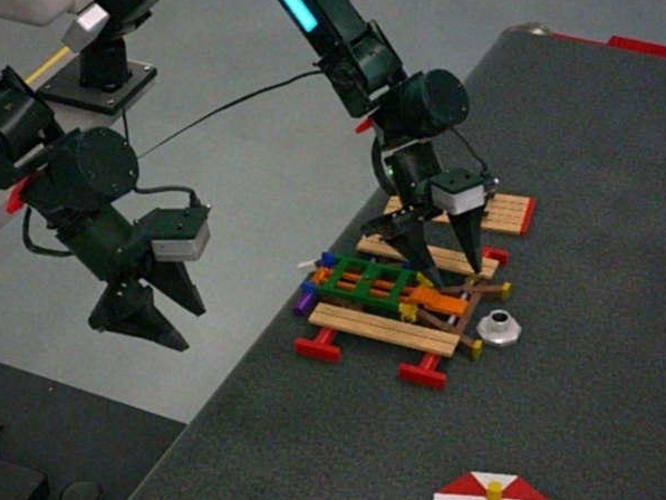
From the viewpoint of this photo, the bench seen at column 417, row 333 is 4.8 ft away.
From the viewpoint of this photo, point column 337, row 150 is 10.7 ft away.
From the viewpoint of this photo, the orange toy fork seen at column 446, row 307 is 4.9 ft away.
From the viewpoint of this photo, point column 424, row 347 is 4.7 ft away.
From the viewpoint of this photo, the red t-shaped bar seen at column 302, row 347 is 4.8 ft away.
